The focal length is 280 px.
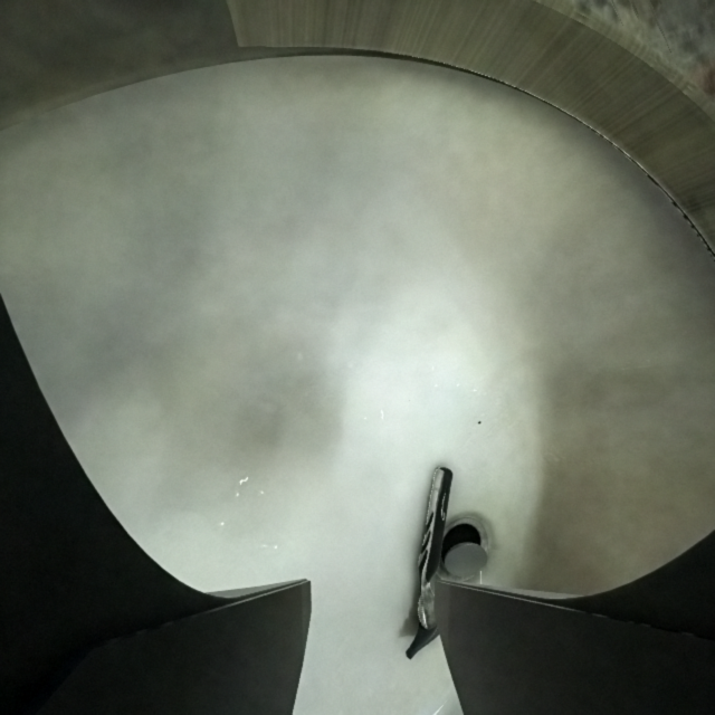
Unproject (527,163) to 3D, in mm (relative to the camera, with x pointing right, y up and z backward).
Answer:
(60, 68, -99)

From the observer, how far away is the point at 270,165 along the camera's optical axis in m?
0.092

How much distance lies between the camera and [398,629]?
217 mm

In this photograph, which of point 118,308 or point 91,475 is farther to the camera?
point 91,475

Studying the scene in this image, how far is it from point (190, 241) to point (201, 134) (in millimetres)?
36

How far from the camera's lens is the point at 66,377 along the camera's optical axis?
0.106m

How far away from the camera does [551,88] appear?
7.4 cm

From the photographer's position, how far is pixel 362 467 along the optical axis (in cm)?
20.0

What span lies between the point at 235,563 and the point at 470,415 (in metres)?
0.190

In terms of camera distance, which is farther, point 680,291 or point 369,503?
point 369,503

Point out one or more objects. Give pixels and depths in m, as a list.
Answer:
- shaving razor [437,522]: 0.209 m

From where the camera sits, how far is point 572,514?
0.202 meters

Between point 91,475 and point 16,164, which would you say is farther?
point 91,475

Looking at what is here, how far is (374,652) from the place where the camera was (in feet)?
0.691

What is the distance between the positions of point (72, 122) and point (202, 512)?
17.8 cm

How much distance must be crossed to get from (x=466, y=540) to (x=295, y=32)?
306 mm

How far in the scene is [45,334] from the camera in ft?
0.308

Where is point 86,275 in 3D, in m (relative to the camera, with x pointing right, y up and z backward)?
(-0.087, 0.026, -0.091)
